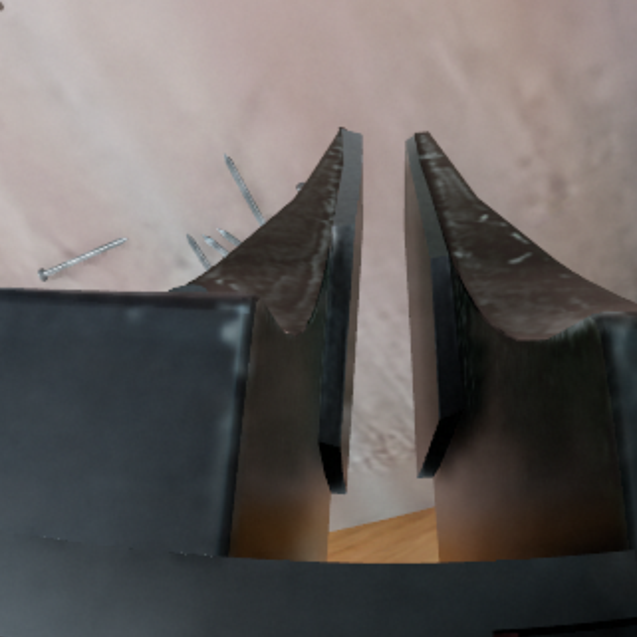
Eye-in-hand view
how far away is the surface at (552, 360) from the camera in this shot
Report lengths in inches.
1.7 inches, roughly.
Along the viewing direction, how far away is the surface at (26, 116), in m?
Roughly 0.207 meters from the viewpoint.
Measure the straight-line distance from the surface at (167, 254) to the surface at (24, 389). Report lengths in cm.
About 21.1 centimeters.
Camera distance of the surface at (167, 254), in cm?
Estimated at 23.9 centimeters.
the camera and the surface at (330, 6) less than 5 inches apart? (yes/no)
no
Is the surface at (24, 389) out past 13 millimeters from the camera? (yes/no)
yes
